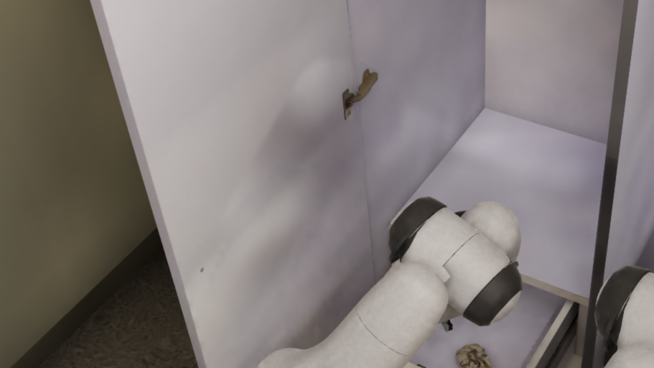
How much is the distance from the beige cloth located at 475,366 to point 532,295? 0.27 m
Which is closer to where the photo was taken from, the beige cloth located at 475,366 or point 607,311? point 607,311
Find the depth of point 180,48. 1.47 m
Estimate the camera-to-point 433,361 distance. 2.20 m
